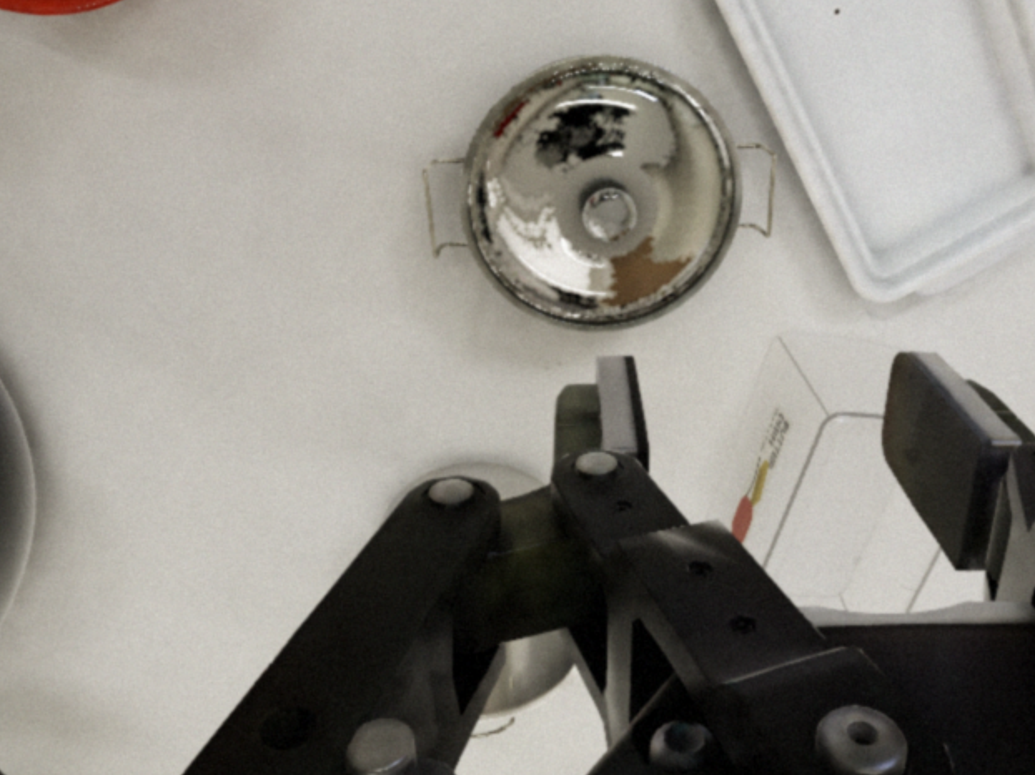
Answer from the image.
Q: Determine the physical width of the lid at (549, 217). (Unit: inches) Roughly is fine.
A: It measures about 4 in.
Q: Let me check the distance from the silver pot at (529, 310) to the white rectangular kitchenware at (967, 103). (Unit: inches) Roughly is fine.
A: 7 in
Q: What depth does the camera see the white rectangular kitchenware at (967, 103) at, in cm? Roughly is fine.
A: Estimated at 37 cm.
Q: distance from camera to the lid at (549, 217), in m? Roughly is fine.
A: 0.32 m from the camera.
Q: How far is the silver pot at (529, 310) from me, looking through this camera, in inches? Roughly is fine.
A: Depth: 14 in.
